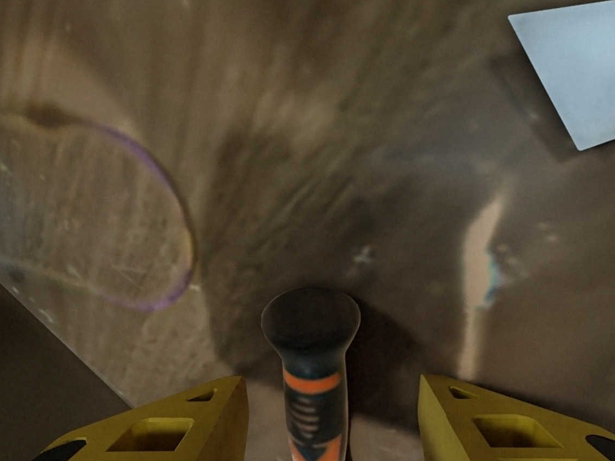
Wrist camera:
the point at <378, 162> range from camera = 71 mm
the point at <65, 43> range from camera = 89 mm
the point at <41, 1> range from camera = 87 mm
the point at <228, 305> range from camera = 103 mm
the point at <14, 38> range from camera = 94 mm
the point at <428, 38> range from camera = 60 mm
